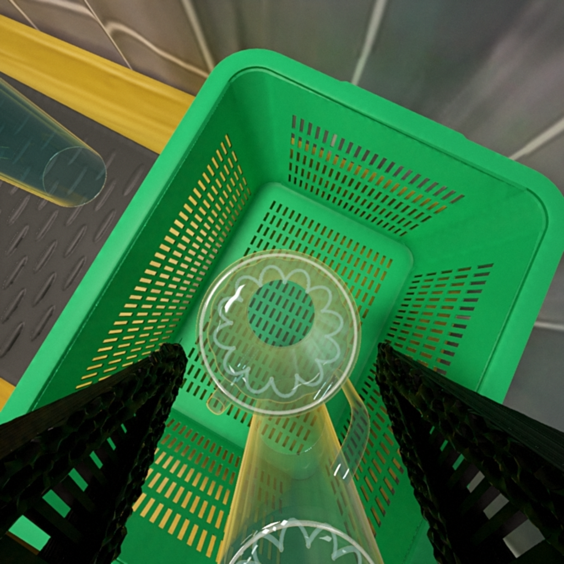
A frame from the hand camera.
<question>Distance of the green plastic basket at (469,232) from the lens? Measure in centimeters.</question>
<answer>16.9</answer>
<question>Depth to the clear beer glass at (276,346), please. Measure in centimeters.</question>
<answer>8.5</answer>
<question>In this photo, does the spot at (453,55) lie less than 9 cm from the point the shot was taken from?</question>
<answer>No.</answer>
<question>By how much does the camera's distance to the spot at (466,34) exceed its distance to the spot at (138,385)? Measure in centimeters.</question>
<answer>6.1</answer>
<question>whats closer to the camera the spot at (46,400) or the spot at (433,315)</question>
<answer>spot at (46,400)</answer>
